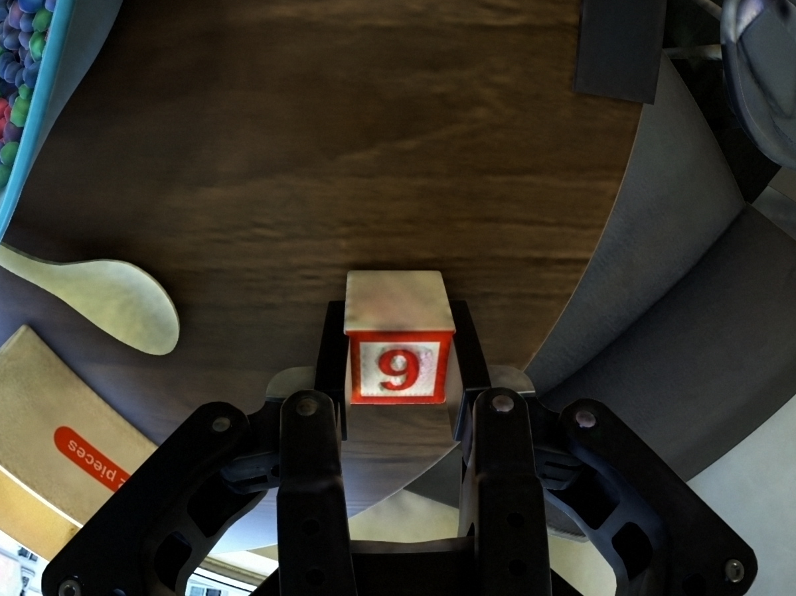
How far sideways must you move the gripper to be aligned with the white spoon? Report lengths in cm. Just the number. Use signs: + is right.
Answer: -10.5
